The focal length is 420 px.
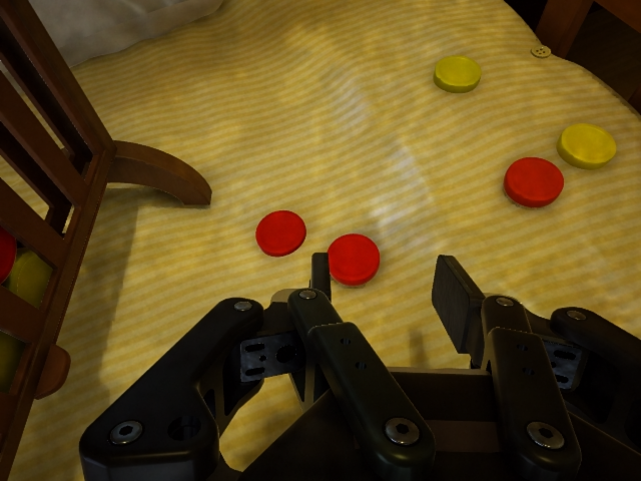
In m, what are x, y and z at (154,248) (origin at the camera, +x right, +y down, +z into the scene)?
(-0.108, 0.005, 0.275)

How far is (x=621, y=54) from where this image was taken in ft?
4.921

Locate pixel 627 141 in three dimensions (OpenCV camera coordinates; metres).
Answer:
(0.192, -0.062, 0.264)

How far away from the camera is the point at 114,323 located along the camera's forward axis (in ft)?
0.817

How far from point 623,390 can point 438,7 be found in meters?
0.330

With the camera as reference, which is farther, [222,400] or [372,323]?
[372,323]

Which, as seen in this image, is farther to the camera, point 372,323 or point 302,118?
point 302,118

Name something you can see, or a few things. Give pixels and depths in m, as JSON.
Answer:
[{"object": "yellow circle", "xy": [578, 138], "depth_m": 0.259}, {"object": "red circle", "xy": [360, 252], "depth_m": 0.250}, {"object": "brown game rack", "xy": [109, 161], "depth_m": 0.239}]

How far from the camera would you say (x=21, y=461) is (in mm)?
216

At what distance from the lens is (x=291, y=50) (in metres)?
0.340

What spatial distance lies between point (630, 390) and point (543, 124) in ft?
0.707

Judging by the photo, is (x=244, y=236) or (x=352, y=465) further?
(x=244, y=236)

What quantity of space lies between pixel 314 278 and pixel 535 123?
213 mm

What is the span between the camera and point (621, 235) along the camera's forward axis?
0.773 feet

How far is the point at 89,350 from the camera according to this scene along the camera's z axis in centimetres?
24.1

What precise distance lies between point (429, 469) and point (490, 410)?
0.025 m

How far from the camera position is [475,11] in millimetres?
336

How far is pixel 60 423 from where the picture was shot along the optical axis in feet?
0.737
